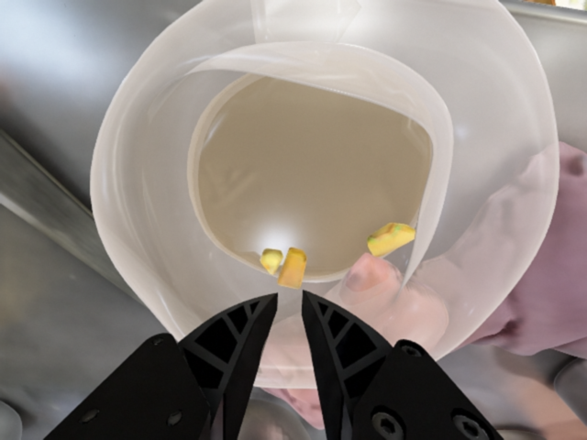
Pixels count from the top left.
Can you see whether pixel (562,270) or pixel (329,432) is farther from the camera?
Pixel (562,270).
depth from camera for the yellow food chunk at (285,279)
[m] Roughly is fine.
About 0.13 m.
Estimate the true distance between pixel (71,275) and pixel (577,302). [m] Roughly is fine.
About 0.31 m.
Judging from the image, how far is pixel (573,279) from the yellow food chunk at (285,279), in m? Roughly is fine.
About 0.14 m.
Find the distance between pixel (475,383) and pixel (562,270). [m] Roughly is fine.
About 0.20 m.
How far is pixel (475,383) from me, looking through this camera, in m? Roughly is fine.
About 0.21 m.
Calculate the distance from pixel (248,387) to pixel (329,432). [m] Roughly is fine.
About 0.03 m.
What's the camera's distance to pixel (577,302), in m? Roughly is fine.
About 0.09 m.
